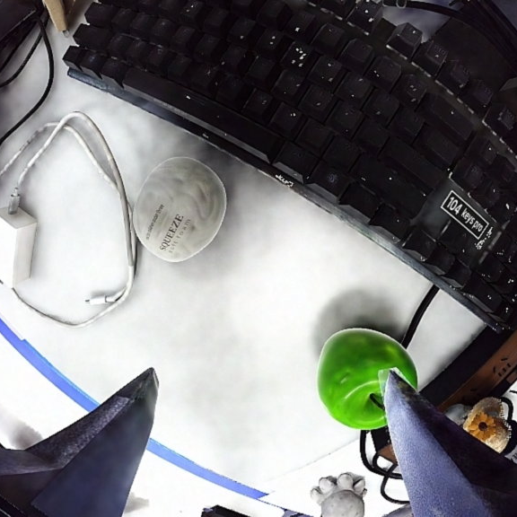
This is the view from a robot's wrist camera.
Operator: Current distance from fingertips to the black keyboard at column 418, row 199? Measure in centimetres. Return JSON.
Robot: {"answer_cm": 13.4}
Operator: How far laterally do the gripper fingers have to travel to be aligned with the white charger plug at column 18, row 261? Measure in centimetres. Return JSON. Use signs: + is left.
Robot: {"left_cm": 24.7}
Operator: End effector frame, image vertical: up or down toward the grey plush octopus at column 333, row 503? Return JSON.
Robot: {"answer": "down"}
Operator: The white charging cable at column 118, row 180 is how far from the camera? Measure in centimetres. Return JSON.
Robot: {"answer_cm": 16.6}
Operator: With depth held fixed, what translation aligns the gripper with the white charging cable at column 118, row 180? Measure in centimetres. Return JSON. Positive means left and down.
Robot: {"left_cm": 10.3, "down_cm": -6.4}
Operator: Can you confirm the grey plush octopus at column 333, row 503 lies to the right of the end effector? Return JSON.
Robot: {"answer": true}
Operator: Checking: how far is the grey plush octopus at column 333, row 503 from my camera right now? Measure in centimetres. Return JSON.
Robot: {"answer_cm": 27.5}
